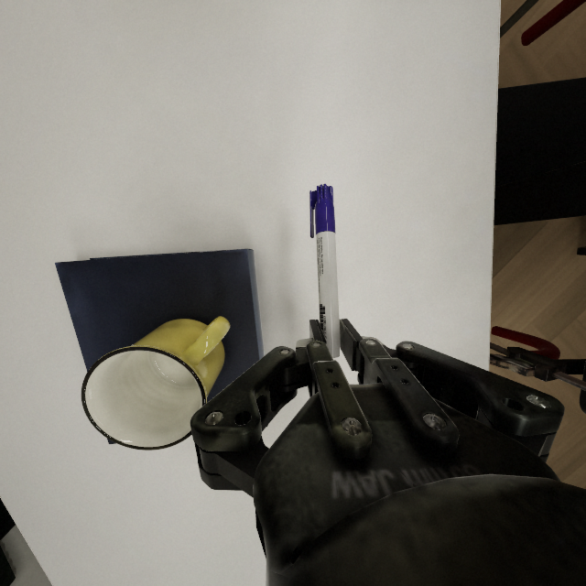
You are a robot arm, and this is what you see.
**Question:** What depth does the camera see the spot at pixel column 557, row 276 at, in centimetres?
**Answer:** 110.4 centimetres

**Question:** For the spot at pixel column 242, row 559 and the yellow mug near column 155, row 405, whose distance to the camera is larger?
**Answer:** The spot at pixel column 242, row 559

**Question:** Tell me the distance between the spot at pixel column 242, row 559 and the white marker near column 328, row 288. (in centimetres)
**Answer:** 56.2 centimetres

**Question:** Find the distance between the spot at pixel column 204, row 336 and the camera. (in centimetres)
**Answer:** 18.0 centimetres

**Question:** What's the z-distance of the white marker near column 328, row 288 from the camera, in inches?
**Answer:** 6.1 inches

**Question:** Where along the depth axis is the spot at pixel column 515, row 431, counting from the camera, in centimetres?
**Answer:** 7.2 centimetres

